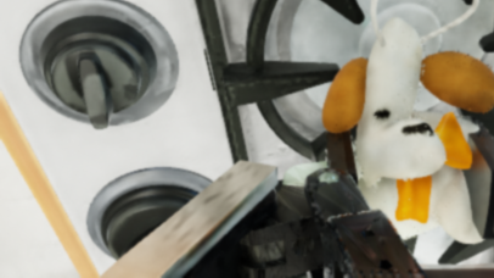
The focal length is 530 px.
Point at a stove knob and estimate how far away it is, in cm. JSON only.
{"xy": [119, 56], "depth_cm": 16.6}
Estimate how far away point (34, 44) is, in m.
0.17
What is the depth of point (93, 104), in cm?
16.6
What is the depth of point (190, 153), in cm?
21.2
